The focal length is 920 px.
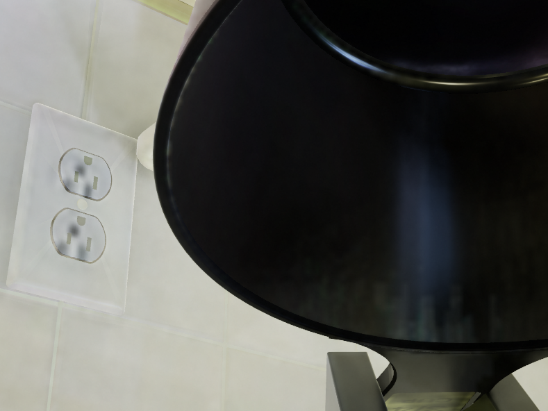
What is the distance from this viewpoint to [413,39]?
0.418 feet

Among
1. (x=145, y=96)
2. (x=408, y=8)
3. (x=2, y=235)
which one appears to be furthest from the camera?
(x=145, y=96)

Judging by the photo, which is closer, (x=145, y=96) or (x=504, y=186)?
(x=504, y=186)

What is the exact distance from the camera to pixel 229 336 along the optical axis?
57.2 cm

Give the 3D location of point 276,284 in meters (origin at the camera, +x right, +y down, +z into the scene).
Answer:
(0.000, 0.010, 0.116)

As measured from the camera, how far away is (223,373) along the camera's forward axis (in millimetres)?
560

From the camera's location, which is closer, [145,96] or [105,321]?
[105,321]

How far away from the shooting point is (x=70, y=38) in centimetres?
57.0

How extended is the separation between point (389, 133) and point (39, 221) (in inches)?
15.80

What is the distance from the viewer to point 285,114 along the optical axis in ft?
0.392

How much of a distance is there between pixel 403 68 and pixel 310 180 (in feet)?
0.079

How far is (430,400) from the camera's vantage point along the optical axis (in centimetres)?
15.8

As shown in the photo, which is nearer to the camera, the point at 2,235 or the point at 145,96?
the point at 2,235

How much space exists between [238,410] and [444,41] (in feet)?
1.495

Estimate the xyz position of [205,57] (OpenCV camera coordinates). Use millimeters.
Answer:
(-7, -15, 91)

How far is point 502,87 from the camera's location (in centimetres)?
13.6

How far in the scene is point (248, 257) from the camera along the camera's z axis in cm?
11.2

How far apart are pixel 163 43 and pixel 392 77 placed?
503 mm

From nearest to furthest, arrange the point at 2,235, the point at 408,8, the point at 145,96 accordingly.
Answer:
the point at 408,8 < the point at 2,235 < the point at 145,96

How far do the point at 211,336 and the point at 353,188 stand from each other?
17.53 inches

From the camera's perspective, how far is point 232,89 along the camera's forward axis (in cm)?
10.6

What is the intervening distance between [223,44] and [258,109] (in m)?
0.015

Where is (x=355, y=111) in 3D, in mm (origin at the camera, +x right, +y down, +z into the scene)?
(12, -13, 130)
